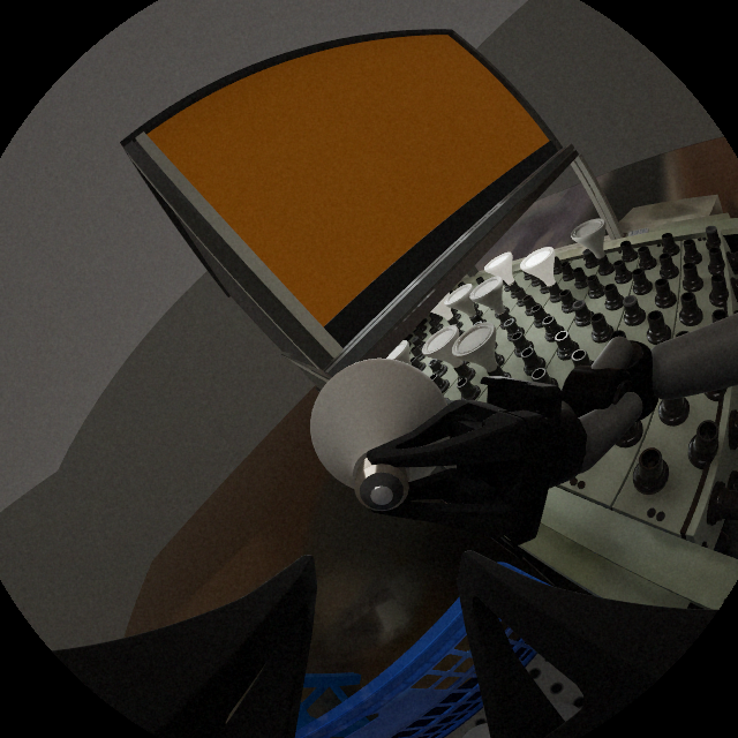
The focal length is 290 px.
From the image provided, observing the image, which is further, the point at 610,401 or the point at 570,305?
the point at 570,305

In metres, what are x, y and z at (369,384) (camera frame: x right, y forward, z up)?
(0.000, 0.214, -0.011)

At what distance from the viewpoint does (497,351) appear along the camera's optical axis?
0.816 m

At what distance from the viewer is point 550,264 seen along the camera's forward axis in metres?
0.681

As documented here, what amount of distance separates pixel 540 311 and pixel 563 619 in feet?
2.768

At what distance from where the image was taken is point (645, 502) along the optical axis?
241 mm

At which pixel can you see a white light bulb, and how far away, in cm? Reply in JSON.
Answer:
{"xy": [490, 293], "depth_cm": 78.7}

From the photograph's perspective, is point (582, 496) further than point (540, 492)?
Yes

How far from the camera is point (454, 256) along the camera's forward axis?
0.434 meters

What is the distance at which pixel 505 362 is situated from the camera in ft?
2.456

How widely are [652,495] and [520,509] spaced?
13.04 inches

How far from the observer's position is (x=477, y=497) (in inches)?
5.94

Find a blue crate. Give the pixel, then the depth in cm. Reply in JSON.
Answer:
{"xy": [446, 630], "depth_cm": 21.3}

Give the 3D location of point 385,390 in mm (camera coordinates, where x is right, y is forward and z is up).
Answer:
(12, 208, -15)

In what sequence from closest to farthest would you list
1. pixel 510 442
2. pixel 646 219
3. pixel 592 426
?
pixel 510 442 < pixel 592 426 < pixel 646 219

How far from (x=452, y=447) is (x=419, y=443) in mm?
31

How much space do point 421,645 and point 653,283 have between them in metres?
0.867

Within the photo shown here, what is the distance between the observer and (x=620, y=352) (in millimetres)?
184

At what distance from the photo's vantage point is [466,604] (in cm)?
6.0
